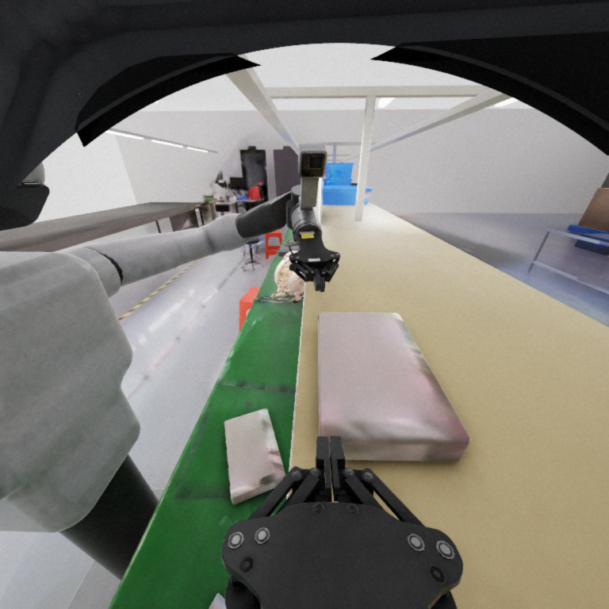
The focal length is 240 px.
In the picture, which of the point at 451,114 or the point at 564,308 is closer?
the point at 564,308

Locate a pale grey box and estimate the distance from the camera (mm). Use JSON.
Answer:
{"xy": [258, 436], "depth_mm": 601}

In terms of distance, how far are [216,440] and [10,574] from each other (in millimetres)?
1190

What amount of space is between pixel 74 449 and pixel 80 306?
207 mm

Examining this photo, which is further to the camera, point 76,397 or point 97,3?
point 76,397

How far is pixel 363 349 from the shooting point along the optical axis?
0.281 meters

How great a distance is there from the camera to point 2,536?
101.7 centimetres

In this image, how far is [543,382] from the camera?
0.898 feet

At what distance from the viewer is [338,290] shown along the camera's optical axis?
488 millimetres

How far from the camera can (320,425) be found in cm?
19.7

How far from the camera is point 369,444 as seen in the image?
18.7cm

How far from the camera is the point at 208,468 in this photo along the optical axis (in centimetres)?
56.3

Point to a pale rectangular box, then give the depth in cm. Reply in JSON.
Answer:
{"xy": [364, 404], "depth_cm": 21.4}

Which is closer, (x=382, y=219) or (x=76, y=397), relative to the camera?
(x=76, y=397)

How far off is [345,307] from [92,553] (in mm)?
676

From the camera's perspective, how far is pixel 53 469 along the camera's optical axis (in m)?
0.310

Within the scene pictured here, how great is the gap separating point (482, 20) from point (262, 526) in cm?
13.9

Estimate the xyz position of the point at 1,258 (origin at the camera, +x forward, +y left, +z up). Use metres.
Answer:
(0.297, 0.381, 0.057)

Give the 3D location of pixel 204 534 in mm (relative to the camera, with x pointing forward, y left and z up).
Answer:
(460, 195, -449)
